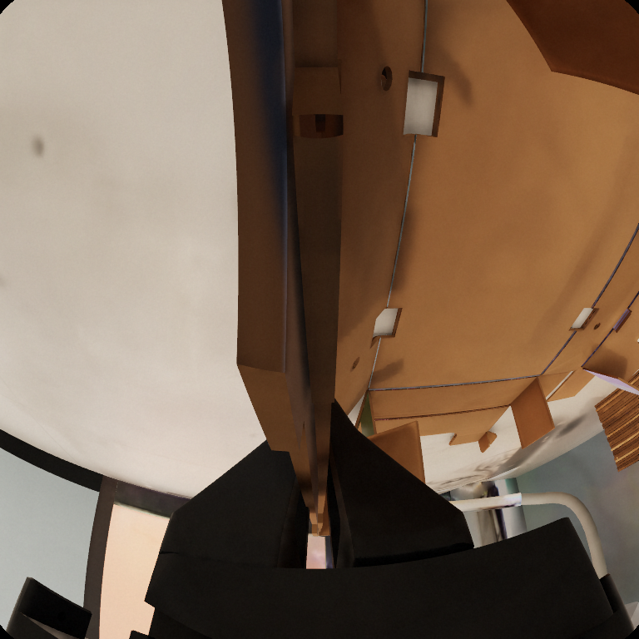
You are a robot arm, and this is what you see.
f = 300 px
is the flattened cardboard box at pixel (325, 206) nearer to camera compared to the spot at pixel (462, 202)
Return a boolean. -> true
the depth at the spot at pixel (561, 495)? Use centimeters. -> about 60 centimeters
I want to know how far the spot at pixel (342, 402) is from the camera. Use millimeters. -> about 264 millimeters
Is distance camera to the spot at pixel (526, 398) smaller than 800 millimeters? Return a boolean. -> true
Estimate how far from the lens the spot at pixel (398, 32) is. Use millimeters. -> about 86 millimeters
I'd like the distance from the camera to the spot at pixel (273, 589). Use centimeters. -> about 3 centimeters
